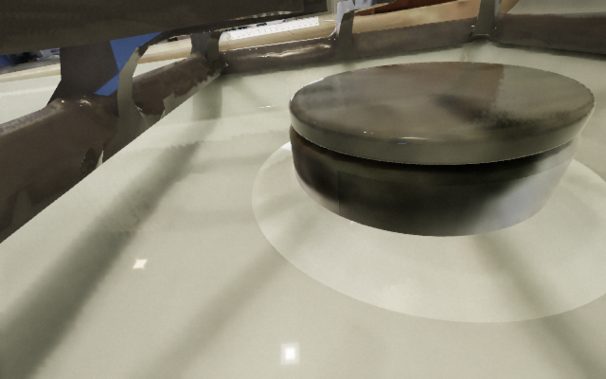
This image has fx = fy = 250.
> How far off is point <436, 60> from whoever took this picture? Answer in a sentence.
It's about 176 mm away.
> Depth-wise, which is further back, point <240, 179> or the burner cap at <431, 115>? Answer in a sentence.
Point <240, 179> is farther.
> Please determine whether point <592, 68> is closer to the camera than point <267, 223>.
nope
> Point <543, 163>: more than 100 mm from the lens or not?
nope
> Distance of the burner cap at <431, 115> relative to point <543, 163>? Answer in a sentence.
My estimate is 24 mm.
